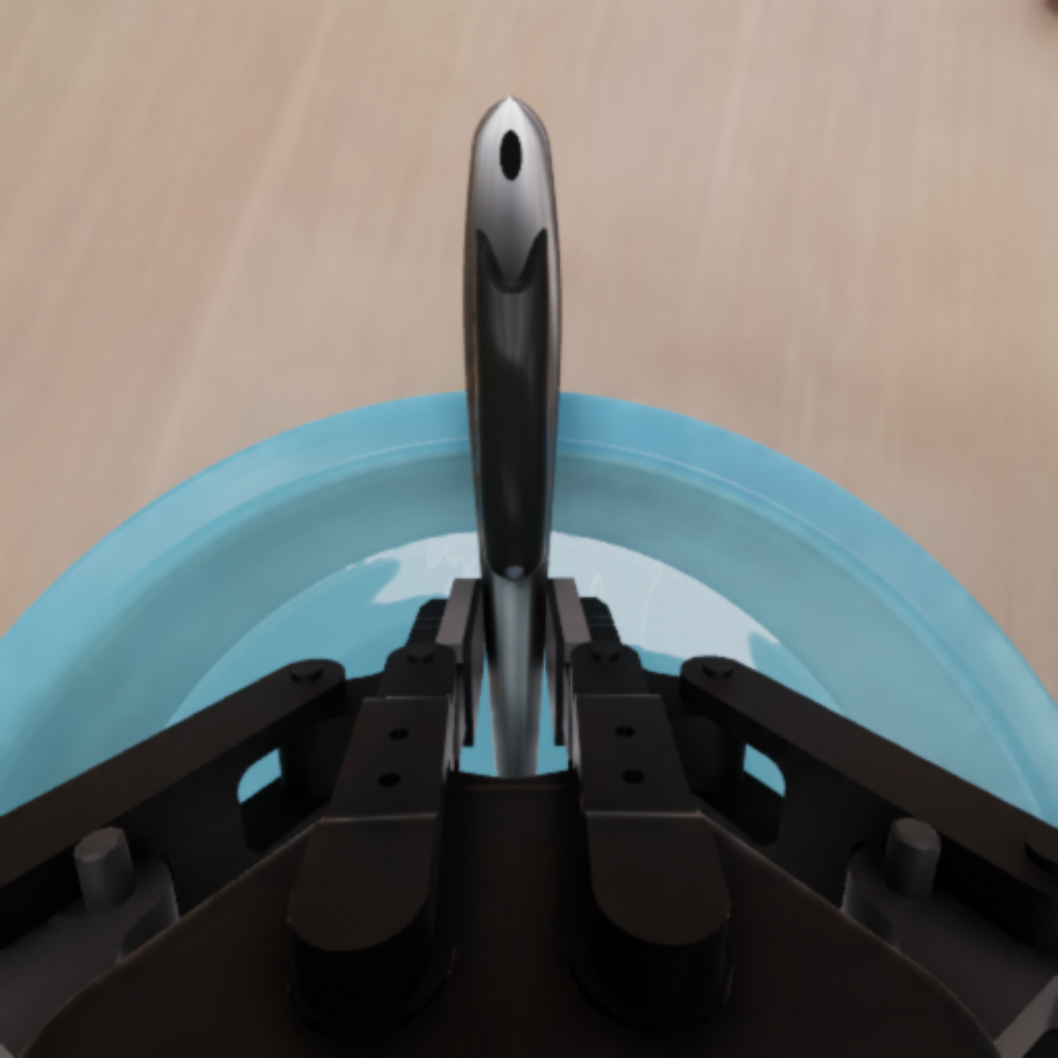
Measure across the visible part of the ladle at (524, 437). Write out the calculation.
Physical span ≈ 1.9 cm
Opposite edges: (469, 437), (557, 437)
Apparent span = 557 - 469 = 88 px
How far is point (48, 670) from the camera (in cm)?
14.3
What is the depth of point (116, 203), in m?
0.27
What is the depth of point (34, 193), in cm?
27.4
